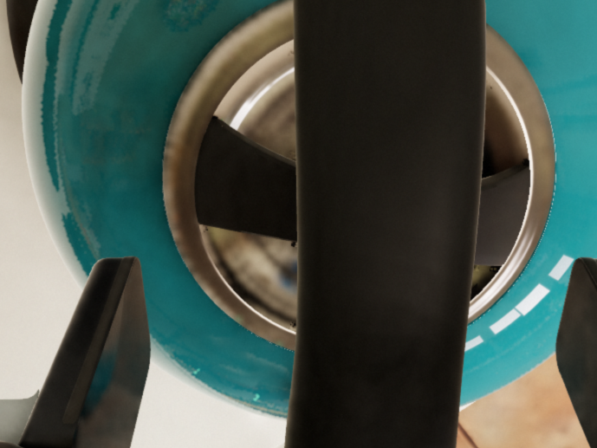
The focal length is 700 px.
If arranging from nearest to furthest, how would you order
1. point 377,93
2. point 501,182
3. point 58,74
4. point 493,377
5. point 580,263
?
point 377,93, point 580,263, point 501,182, point 58,74, point 493,377

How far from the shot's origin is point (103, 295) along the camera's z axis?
0.097m

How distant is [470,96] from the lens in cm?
8.6

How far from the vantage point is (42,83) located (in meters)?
0.184

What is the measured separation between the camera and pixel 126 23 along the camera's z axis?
0.164 m

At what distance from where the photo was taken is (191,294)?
0.590 ft

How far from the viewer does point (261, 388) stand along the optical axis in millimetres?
199

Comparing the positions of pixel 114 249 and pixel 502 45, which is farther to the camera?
pixel 114 249

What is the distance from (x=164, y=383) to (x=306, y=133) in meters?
0.261

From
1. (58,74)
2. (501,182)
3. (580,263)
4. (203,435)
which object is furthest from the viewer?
(203,435)

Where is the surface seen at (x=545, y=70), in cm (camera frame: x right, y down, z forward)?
(5.7, -3.5, 15.9)

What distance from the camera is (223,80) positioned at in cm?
15.2

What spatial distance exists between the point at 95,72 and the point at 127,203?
0.108ft

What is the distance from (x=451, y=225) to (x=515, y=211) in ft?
0.266

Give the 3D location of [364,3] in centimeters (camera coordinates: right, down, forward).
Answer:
(0.8, -2.8, 8.6)

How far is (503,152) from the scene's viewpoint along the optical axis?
0.164 metres

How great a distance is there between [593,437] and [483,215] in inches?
2.40

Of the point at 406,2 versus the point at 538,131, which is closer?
the point at 406,2

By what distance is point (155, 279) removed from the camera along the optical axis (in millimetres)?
182

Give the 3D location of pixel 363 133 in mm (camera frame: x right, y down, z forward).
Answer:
(8, -11, 85)

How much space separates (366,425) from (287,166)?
0.219ft

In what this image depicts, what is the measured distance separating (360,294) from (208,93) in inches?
3.22

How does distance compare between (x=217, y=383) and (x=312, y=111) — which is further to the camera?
(x=217, y=383)
